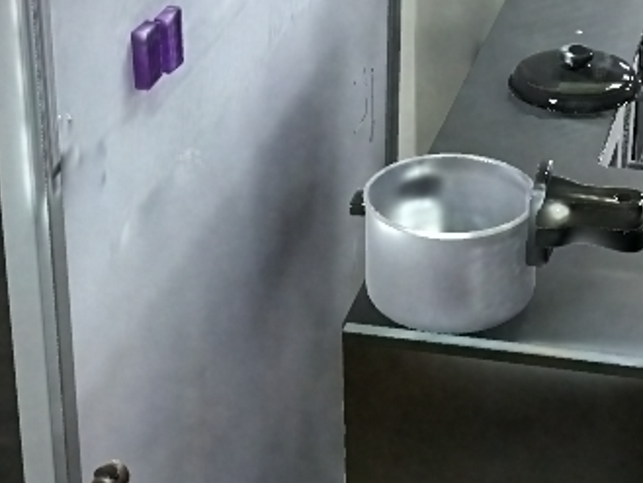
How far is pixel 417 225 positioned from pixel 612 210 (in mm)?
177

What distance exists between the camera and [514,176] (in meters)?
1.482

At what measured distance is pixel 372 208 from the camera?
1432mm

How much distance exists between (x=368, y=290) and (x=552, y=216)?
15.3 centimetres

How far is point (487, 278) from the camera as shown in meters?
1.420

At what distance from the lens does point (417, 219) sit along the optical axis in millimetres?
1523

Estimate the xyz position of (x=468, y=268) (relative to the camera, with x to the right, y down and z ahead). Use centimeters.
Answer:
(10.3, 1.9, 141.2)

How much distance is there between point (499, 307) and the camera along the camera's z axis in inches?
56.55

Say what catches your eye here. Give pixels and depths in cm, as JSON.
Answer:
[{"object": "grey pot", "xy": [456, 219], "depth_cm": 152.7}, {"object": "black lid", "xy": [550, 88], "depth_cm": 177.7}]

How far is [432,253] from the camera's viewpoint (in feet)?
4.616

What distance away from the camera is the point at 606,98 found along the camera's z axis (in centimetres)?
176.9

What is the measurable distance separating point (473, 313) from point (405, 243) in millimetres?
72

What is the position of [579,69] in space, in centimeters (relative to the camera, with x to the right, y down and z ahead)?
(23.1, -15.4, 179.9)

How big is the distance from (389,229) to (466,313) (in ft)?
0.267

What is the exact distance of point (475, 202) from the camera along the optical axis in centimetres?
151.6
